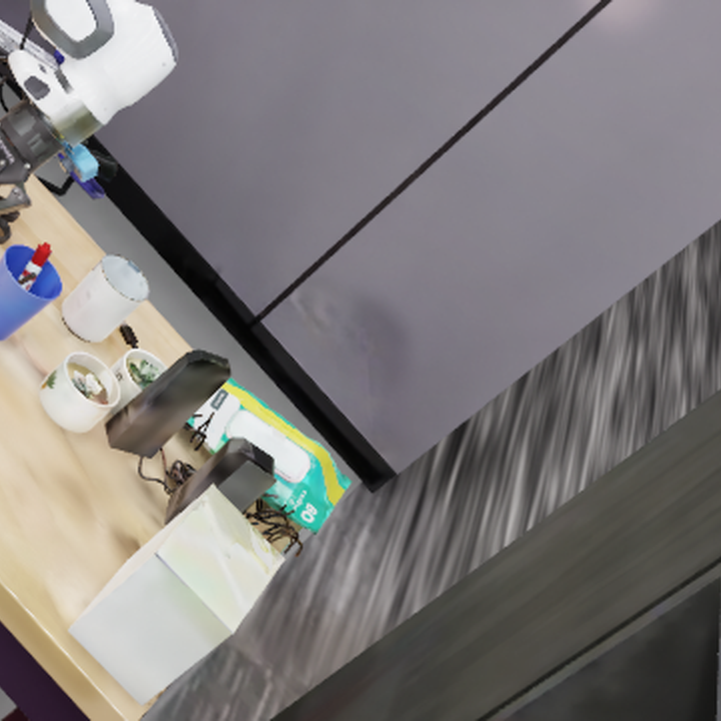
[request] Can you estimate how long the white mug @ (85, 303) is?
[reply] 0.12 metres.
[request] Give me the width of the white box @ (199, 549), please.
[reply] 0.22 metres.
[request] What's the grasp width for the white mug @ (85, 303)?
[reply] 0.07 metres.
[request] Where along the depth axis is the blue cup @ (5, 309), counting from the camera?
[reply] 1.92 metres.
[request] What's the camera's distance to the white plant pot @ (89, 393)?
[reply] 1.95 metres.
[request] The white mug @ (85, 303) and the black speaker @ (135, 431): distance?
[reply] 0.18 metres.
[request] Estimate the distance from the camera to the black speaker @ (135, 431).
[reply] 1.97 metres.
